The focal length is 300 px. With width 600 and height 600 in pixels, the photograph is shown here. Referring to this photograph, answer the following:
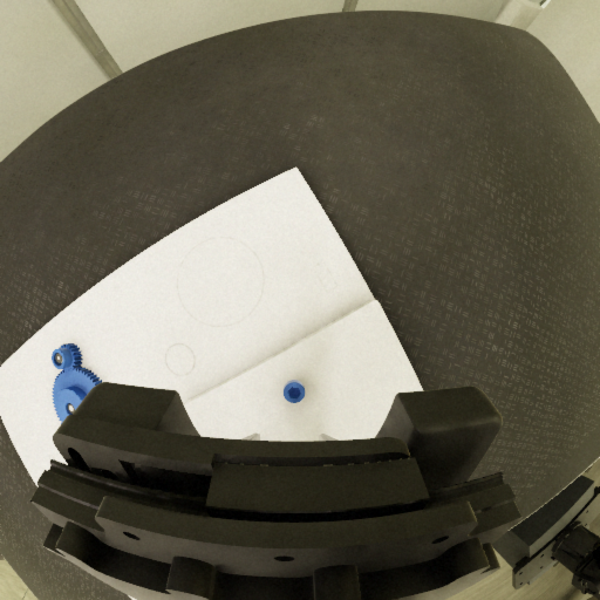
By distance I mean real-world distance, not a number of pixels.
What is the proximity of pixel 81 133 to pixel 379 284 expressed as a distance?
1.040 feet

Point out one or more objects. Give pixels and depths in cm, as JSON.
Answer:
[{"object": "small blue cylinder", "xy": [291, 389], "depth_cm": 17.2}]

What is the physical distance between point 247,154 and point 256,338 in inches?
5.55

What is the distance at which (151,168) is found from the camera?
206 mm

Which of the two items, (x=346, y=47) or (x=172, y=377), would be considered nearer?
(x=172, y=377)

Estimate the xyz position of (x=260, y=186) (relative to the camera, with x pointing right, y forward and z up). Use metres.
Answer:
(-0.028, 0.202, 0.082)

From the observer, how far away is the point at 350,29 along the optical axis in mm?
224

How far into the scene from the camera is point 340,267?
7.92 inches

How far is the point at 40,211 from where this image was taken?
0.653ft

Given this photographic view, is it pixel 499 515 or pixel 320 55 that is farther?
pixel 320 55

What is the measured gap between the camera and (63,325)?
189mm

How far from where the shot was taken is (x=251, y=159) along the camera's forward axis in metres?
0.21

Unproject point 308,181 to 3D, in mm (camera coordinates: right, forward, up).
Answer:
(7, 210, 90)

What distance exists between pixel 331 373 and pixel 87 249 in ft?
0.71

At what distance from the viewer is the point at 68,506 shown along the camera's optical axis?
0.091ft

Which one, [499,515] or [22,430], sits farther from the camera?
[22,430]

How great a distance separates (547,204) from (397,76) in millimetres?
203

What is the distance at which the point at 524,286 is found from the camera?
215mm
